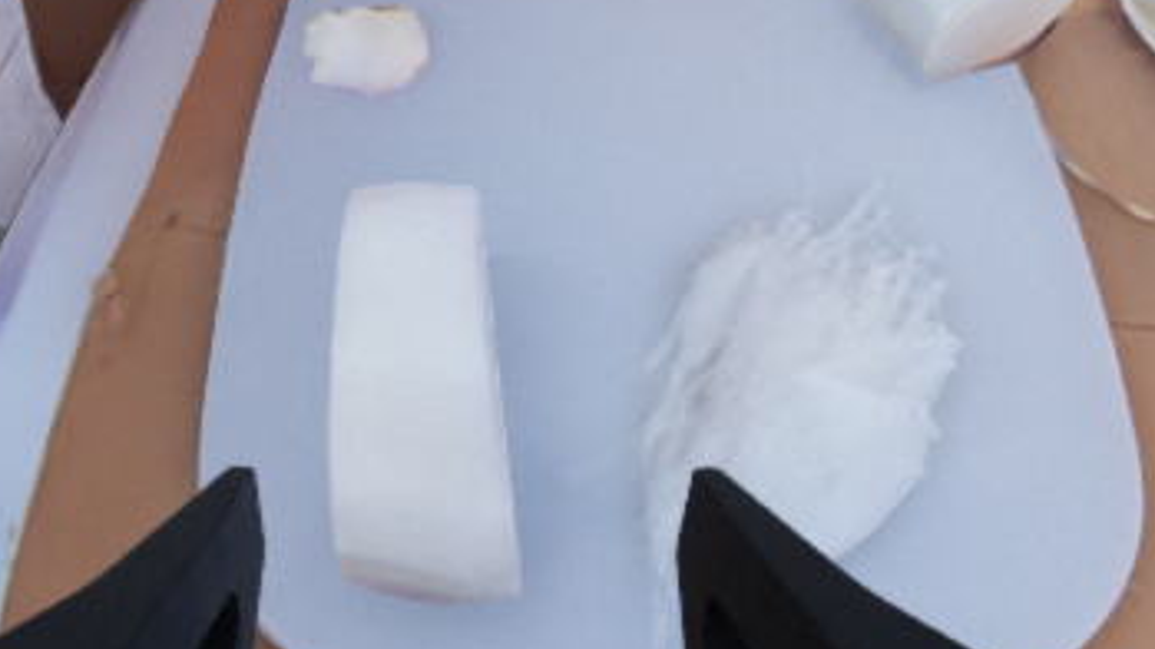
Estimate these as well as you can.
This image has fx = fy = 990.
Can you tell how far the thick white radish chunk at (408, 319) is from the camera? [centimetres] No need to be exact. Roughly 15 cm.
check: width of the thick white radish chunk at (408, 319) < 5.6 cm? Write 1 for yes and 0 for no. 1
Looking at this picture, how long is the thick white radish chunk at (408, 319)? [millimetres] I make the thick white radish chunk at (408, 319) about 71 mm.
